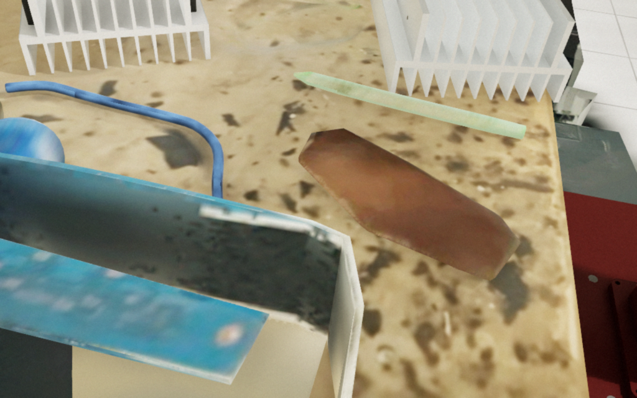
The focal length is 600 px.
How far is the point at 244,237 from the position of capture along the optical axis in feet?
0.667

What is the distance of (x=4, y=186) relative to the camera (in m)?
0.212

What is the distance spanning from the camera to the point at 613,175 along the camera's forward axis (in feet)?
4.331

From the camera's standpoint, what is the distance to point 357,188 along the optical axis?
0.909 feet

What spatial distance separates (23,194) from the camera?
213 mm

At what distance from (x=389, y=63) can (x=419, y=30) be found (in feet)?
0.112

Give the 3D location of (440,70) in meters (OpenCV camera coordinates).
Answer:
(0.071, -0.075, 0.349)

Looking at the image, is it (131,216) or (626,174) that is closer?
(131,216)

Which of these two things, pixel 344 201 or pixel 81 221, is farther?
pixel 344 201

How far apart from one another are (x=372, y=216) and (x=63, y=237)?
12.5 cm

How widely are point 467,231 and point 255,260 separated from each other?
0.102 metres

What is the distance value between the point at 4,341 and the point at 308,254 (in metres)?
0.114

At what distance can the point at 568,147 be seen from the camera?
1.381 m

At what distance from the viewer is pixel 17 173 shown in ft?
0.676

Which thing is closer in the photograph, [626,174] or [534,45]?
[534,45]

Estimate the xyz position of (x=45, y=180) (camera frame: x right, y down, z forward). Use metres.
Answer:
(-0.093, -0.006, 0.206)

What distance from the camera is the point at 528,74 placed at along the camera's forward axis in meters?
0.341
